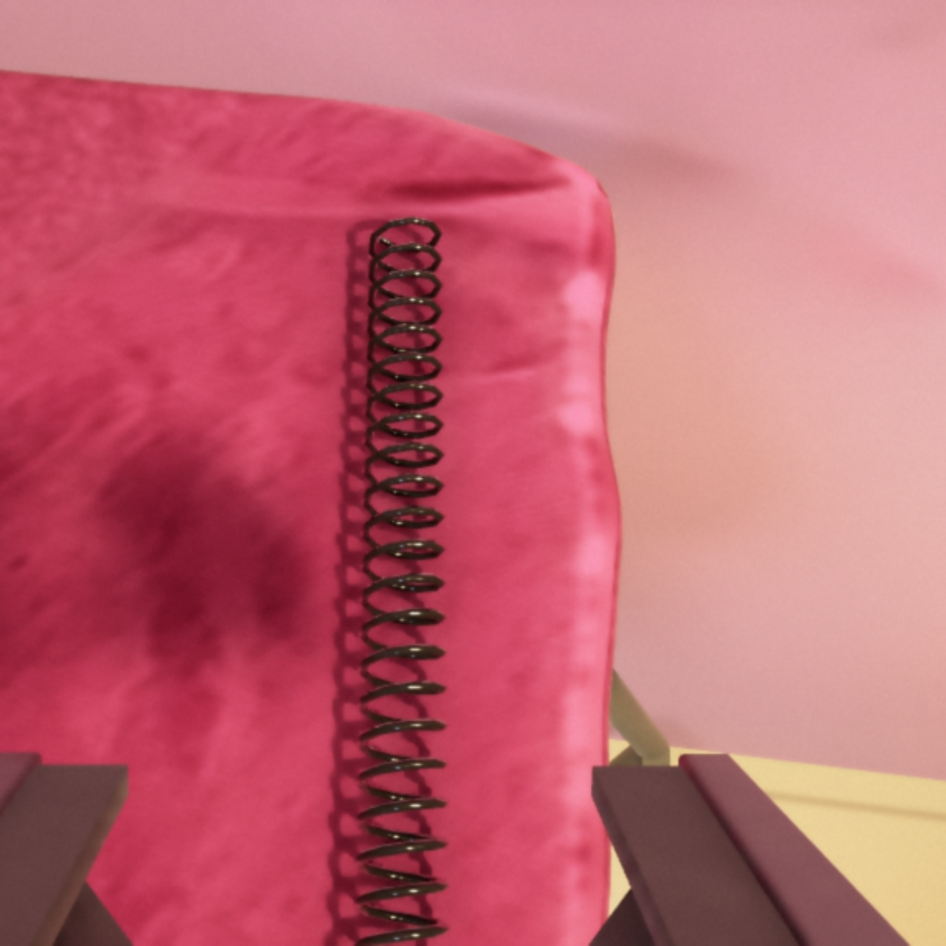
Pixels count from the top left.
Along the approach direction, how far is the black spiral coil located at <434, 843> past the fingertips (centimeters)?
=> 6.5 cm
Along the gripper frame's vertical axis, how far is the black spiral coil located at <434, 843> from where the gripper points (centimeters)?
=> down by 3.2 cm
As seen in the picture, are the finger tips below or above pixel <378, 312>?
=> below
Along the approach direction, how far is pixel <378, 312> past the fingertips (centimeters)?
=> 11.7 cm
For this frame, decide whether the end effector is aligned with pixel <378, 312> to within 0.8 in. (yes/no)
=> no
